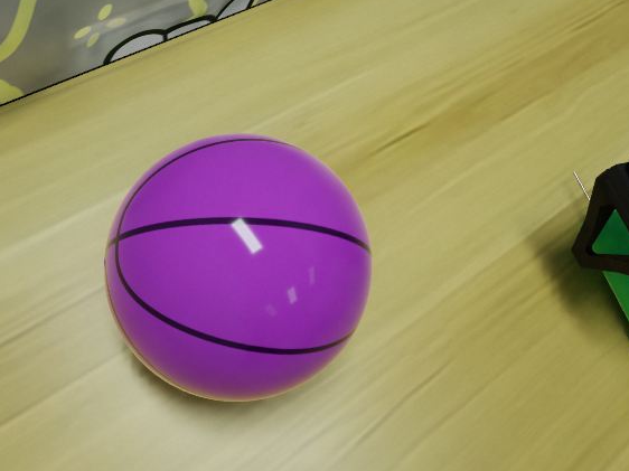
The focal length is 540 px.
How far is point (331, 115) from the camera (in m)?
0.400
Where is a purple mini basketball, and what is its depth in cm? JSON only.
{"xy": [236, 257], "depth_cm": 20.8}
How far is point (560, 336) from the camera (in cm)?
36.1
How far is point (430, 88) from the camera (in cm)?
42.8
